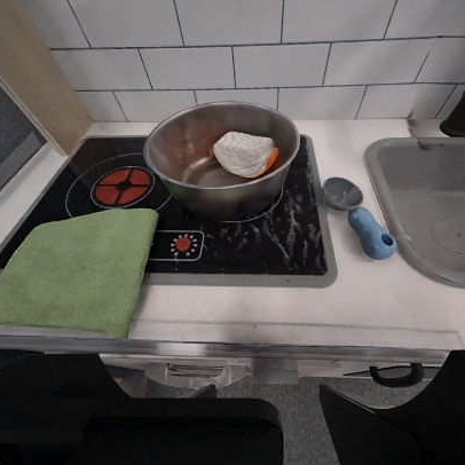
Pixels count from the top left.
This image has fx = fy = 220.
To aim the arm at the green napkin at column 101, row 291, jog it 11.5 cm to the left and 5.6 cm up.
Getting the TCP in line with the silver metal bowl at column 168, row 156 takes 8.9 cm to the left and 15.0 cm up.
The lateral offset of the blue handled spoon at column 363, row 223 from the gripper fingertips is 7.5 cm to the right.
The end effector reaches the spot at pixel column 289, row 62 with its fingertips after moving 2.4 cm to the right, 25.0 cm up and 18.3 cm forward.
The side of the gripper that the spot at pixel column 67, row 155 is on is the left.
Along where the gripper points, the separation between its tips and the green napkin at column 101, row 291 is 2.5 cm.
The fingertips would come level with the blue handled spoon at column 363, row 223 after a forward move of 6.5 cm.
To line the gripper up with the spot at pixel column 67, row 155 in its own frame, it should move 23.2 cm to the left and 15.8 cm up.
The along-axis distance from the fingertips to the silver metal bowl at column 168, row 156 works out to 10.7 cm.
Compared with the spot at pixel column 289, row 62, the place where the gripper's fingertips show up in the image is lower.
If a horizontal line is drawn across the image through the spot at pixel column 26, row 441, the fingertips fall above it.
